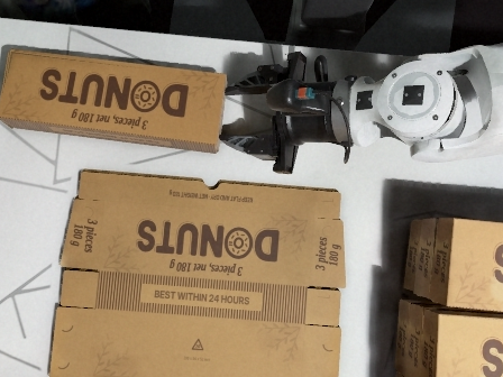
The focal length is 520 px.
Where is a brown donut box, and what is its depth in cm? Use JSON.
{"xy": [106, 85], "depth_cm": 66.0}
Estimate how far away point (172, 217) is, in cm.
68.5
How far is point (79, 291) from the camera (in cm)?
67.3
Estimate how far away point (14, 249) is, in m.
0.690
